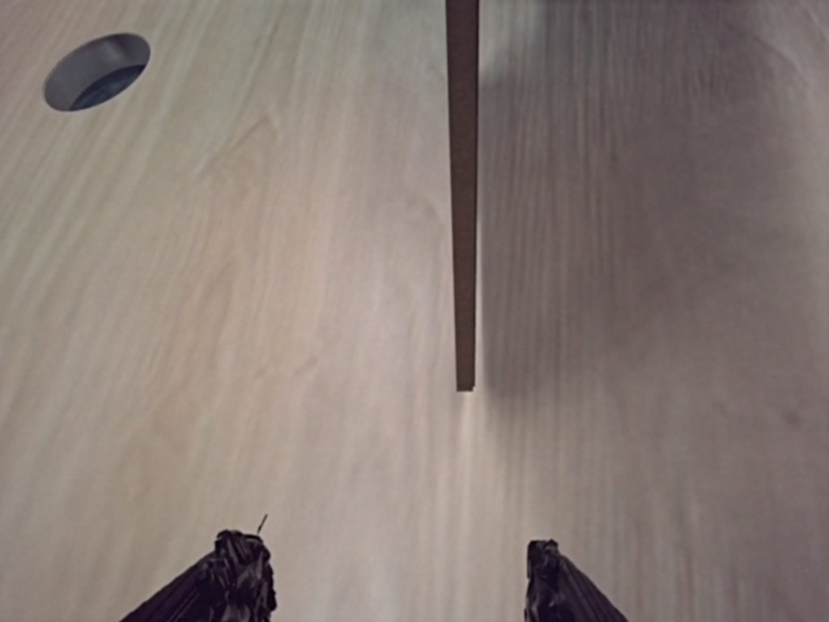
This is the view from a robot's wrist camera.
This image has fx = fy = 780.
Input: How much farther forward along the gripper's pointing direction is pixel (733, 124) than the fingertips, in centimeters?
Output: around 16.0 cm
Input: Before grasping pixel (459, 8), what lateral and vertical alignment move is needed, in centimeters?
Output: right by 0.7 cm and up by 6.5 cm
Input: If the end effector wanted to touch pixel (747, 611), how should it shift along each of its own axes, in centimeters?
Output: right by 6.7 cm, down by 4.8 cm and forward by 4.6 cm
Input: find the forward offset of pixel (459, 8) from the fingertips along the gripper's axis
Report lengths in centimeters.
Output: around 2.7 cm
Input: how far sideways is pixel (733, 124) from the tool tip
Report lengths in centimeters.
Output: right by 9.0 cm
